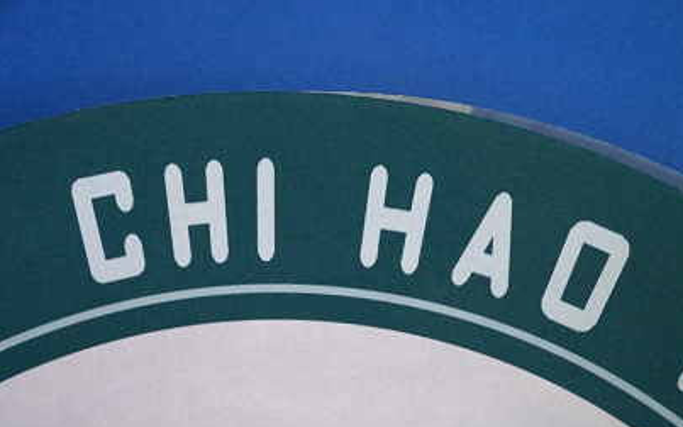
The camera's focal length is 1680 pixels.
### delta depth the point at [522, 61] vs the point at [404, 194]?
5.5 centimeters.

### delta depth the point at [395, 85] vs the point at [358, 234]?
5.0 centimeters.

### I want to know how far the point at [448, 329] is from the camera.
22.2 centimeters.

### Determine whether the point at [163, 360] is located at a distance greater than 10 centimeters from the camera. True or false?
True.

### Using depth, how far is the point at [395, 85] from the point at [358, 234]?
5.6 centimeters.

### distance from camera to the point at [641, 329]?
21.9 centimeters.

